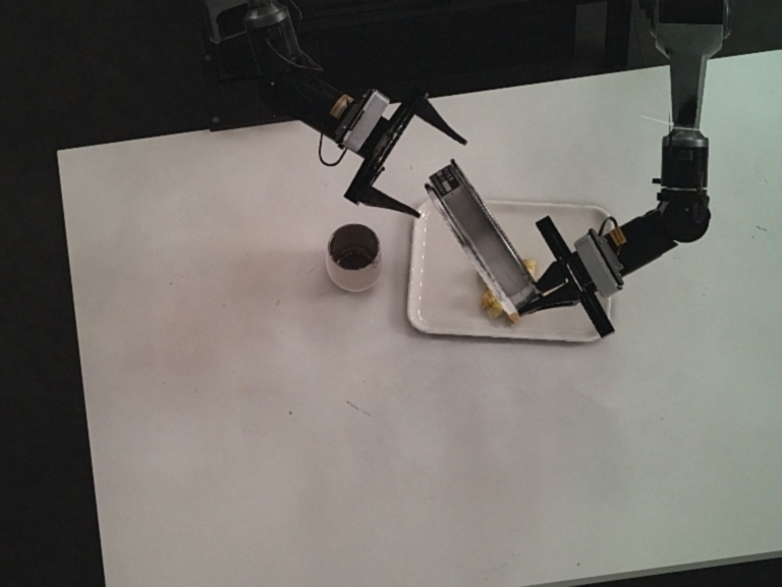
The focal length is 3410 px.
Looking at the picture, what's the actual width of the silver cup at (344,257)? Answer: approx. 0.07 metres
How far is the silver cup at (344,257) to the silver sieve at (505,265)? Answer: approx. 0.37 metres
